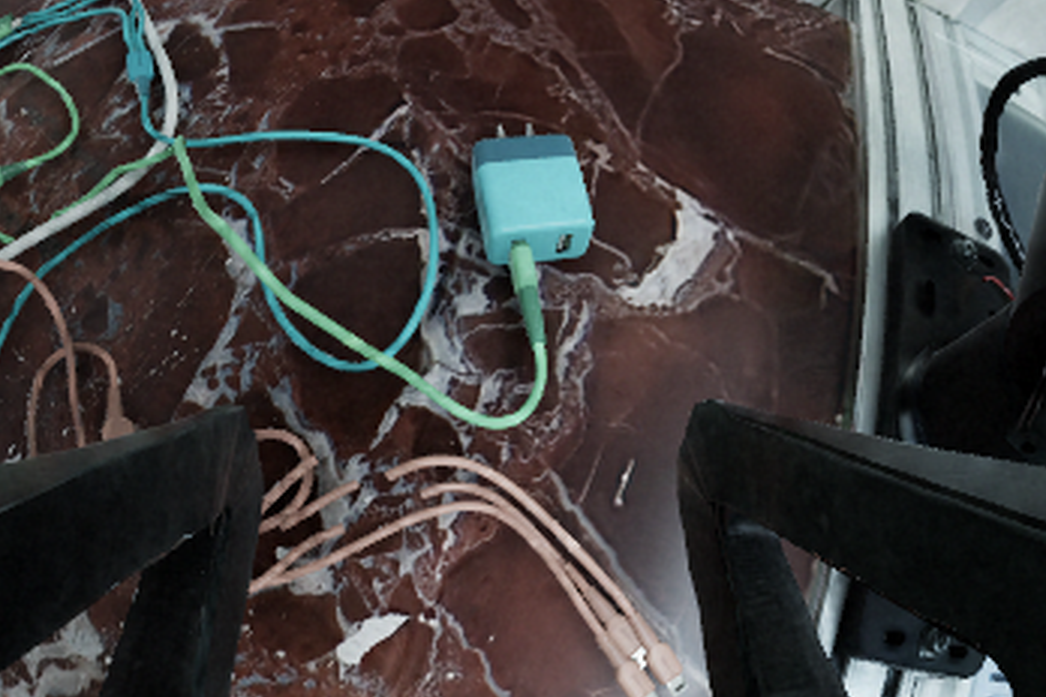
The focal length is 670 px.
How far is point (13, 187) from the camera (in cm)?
28.7
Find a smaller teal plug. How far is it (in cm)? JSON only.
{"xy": [518, 217], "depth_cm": 24.4}
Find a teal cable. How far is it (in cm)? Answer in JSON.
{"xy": [142, 64], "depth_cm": 30.3}
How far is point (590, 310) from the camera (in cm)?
26.0
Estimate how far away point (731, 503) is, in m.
0.07
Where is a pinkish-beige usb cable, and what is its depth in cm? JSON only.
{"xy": [626, 638], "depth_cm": 20.3}
